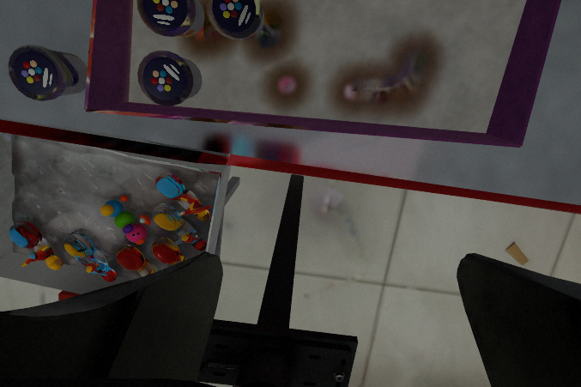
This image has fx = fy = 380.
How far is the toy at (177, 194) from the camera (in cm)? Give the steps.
Physical size ≈ 10.1 cm
Edges: (157, 176), (205, 220)
Size in pixels = √((205 - 157)² + (220 - 176)²) = 65 px
Distance = focal length · physical size / size in pixels = 380 · 10.1 / 65 = 59.0 cm
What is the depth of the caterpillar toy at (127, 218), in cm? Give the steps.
Physical size ≈ 8.1 cm
Edges: (109, 200), (146, 236)
Size in pixels = √((146 - 109)² + (236 - 200)²) = 52 px
Distance = focal length · physical size / size in pixels = 380 · 8.1 / 52 = 59.2 cm
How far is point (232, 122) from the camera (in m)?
0.34
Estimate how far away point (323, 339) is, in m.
0.46
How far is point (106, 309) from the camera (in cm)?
7.5
